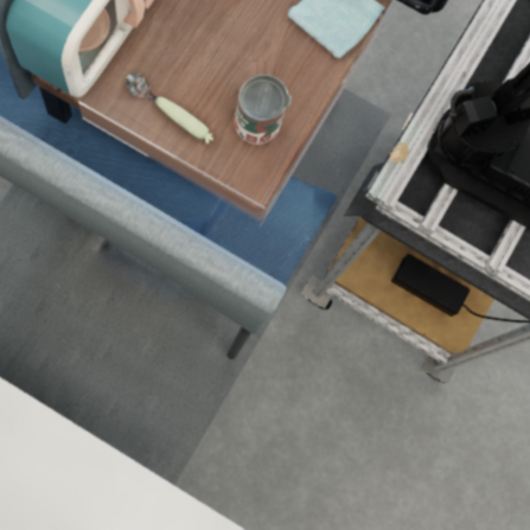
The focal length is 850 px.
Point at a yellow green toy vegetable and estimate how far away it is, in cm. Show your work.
Position in the image: (174, 113)
Edges: (127, 77), (209, 141)
Size in the image = √((209 − 127)² + (141 − 77)²) = 104 px
Physical size ≈ 14.8 cm
Depth = focal length × physical size / size in the image = 850 × 14.8 / 104 = 121.0 cm
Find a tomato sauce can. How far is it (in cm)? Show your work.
Position in the image: (260, 94)
Edges: (246, 140), (273, 76)
Size in the image = √((273 − 246)² + (140 − 76)²) = 69 px
Physical size ≈ 9.9 cm
Depth = focal length × physical size / size in the image = 850 × 9.9 / 69 = 122.0 cm
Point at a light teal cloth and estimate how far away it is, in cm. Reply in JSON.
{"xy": [329, 18], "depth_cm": 123.3}
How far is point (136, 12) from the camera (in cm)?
114.1
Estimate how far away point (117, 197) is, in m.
1.00
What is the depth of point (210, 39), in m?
1.23
